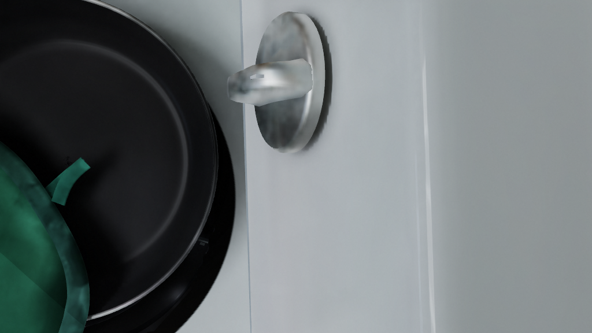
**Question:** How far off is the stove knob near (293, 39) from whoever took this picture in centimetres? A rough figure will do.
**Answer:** 16

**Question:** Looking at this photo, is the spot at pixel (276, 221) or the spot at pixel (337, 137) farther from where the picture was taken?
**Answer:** spot at pixel (276, 221)

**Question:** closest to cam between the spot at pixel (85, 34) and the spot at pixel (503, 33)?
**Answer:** spot at pixel (503, 33)

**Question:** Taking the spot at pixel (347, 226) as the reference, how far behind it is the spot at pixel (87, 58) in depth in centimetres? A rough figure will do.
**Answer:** 19

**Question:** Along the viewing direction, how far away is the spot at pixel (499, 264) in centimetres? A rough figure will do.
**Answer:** 12

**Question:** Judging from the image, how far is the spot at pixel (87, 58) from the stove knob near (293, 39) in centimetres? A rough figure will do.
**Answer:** 23

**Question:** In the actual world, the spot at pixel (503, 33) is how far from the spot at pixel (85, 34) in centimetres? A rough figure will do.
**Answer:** 29

